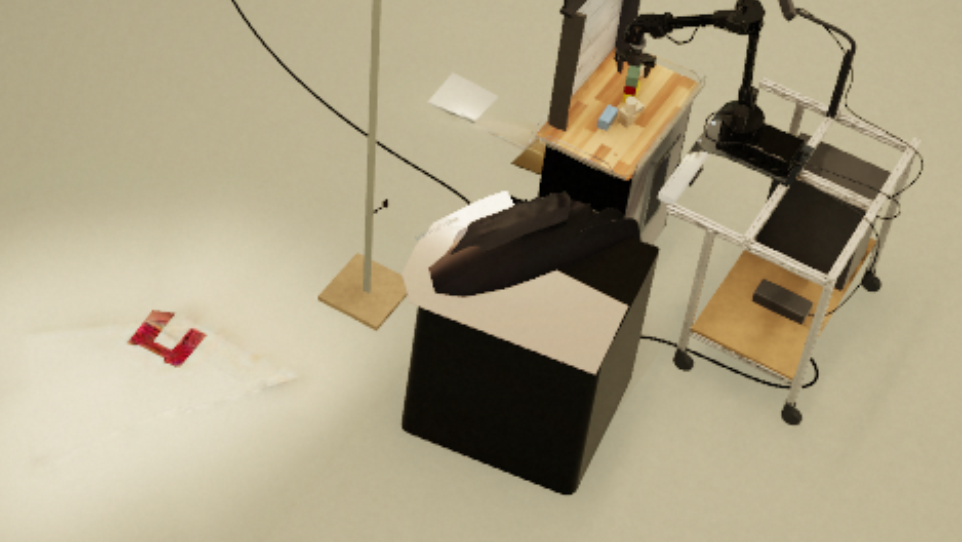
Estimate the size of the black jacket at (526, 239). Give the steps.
Real size ≈ 46.5 cm
Endpoints: (430, 275), (613, 208)
Size in pixels = √((613 - 430)² + (275 - 208)²) = 195 px
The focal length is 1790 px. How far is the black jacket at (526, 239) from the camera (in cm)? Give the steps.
Depth = focal length × real size / size in pixels = 1790 × 46.5 / 195 = 426.8 cm
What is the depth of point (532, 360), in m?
3.93
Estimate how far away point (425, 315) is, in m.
3.98
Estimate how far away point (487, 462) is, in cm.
426.0
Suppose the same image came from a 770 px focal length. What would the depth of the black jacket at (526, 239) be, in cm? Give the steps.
Depth = focal length × real size / size in pixels = 770 × 46.5 / 195 = 183.6 cm
